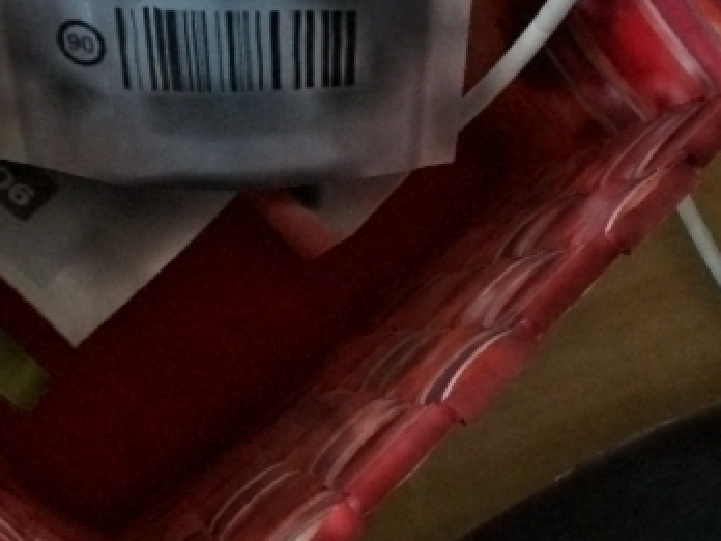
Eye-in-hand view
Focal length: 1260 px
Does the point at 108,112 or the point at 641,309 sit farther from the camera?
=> The point at 641,309.
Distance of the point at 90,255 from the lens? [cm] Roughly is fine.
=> 20 cm.
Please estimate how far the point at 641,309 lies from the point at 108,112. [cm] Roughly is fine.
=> 13 cm.
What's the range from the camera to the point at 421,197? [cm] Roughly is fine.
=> 26 cm.
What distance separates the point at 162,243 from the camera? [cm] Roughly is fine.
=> 21 cm.
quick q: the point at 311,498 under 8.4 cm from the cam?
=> No.
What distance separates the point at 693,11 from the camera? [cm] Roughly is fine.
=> 19 cm.
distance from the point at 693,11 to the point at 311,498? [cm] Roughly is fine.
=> 9 cm.
